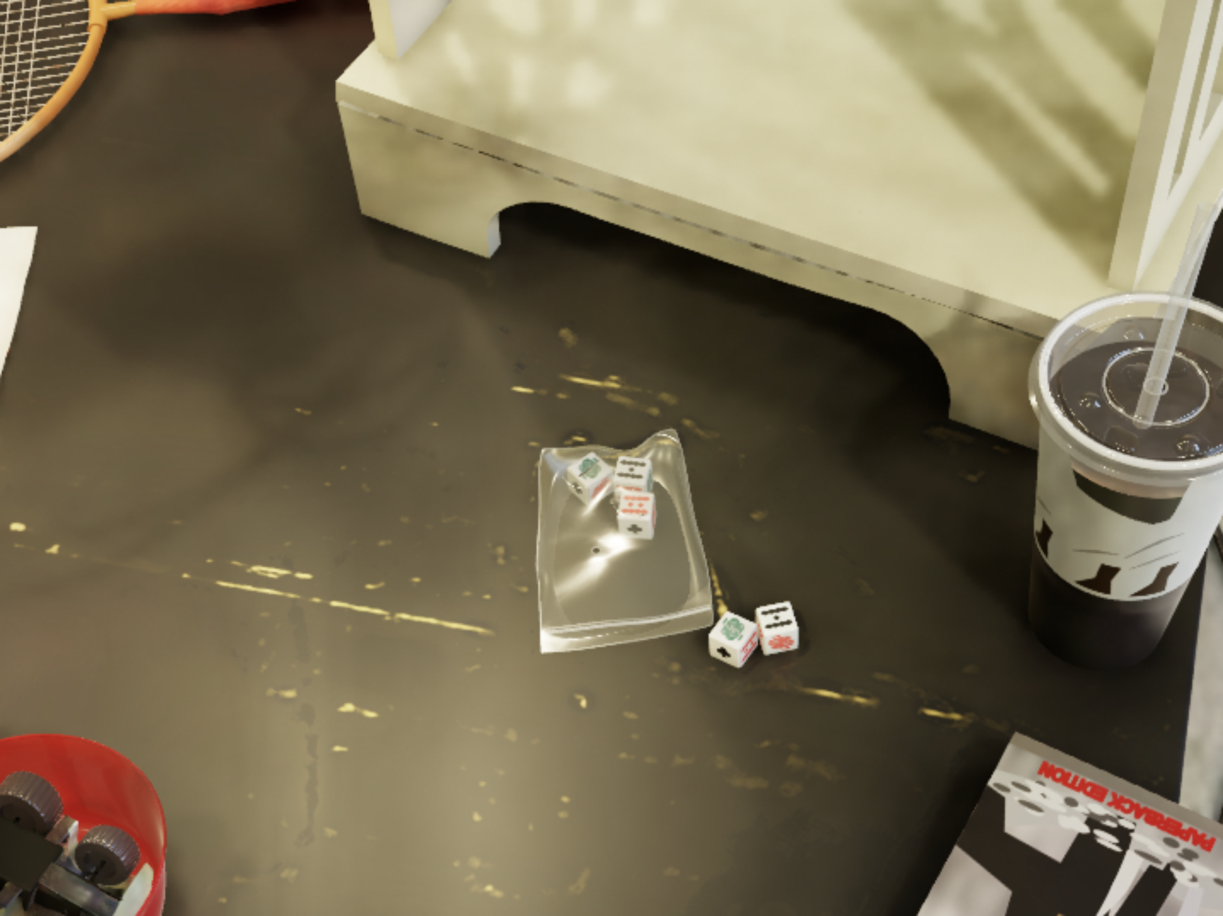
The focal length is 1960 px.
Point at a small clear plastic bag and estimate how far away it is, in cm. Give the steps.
Pixel: (670, 578)
Edges: (536, 553), (698, 528)
Size in pixels = √((698 − 536)² + (553 − 528)²) = 164 px
Actual size ≈ 7.5 cm
Distance = focal length × actual size ÷ size in pixels = 1960 × 7.5 ÷ 164 = 89.6 cm
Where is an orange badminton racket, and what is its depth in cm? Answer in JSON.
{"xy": [96, 26], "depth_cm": 113.7}
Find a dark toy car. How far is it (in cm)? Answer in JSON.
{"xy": [16, 887], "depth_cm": 77.2}
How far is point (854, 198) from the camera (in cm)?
90.6
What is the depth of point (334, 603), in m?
0.901
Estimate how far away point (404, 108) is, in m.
0.967
